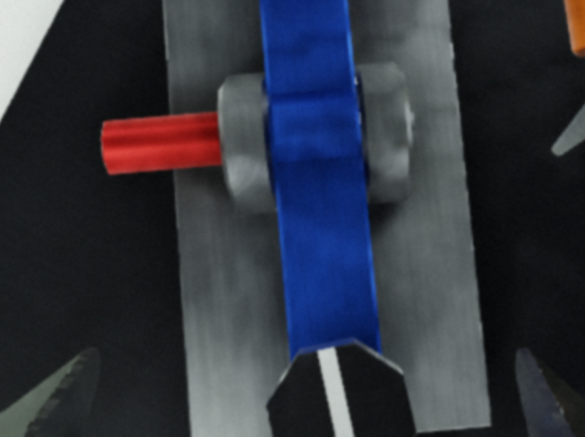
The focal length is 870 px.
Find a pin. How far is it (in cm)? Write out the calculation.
Pixel: (152, 141)
Edges: (158, 116), (163, 170)
Size in pixels = sqrt((163 - 158)^2 + (170 - 116)^2) = 54 px
Actual size ≈ 1.1 cm
Distance from the camera = focal length * actual size / size in pixels = 870 * 1.1 / 54 = 17.7 cm
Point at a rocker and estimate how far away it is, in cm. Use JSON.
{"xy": [323, 186], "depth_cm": 17.3}
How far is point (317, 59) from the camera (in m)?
0.176
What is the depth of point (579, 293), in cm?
21.8
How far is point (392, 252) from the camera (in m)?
0.189
